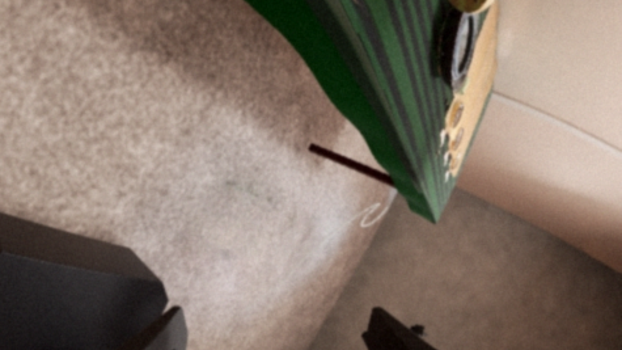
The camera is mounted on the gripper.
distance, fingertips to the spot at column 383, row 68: 40 centimetres
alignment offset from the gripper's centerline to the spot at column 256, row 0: left: 3 centimetres and up: 15 centimetres
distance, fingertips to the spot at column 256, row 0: 36 centimetres
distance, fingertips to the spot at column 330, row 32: 33 centimetres
